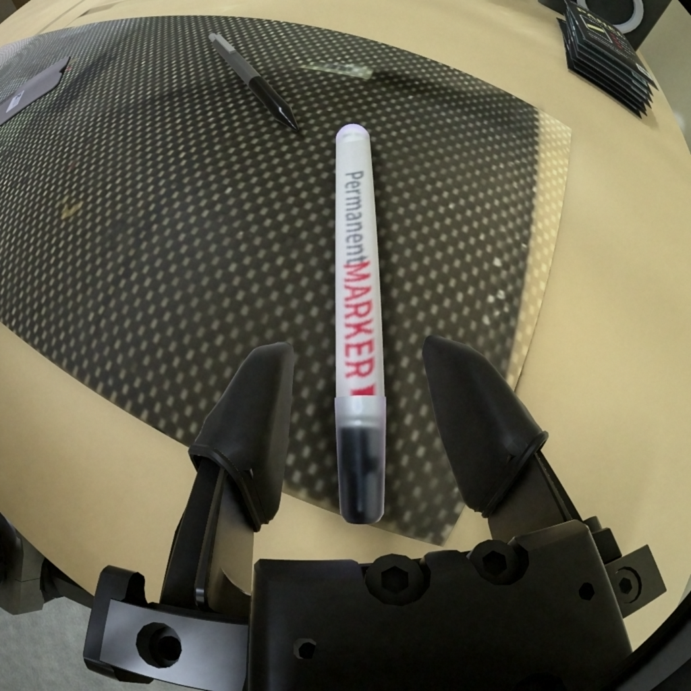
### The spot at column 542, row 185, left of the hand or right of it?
right

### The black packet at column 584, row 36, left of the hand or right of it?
right

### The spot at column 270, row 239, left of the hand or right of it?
left

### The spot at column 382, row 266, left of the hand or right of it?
right

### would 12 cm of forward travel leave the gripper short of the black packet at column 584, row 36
yes

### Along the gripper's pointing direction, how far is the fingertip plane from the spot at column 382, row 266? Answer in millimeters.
~36 mm

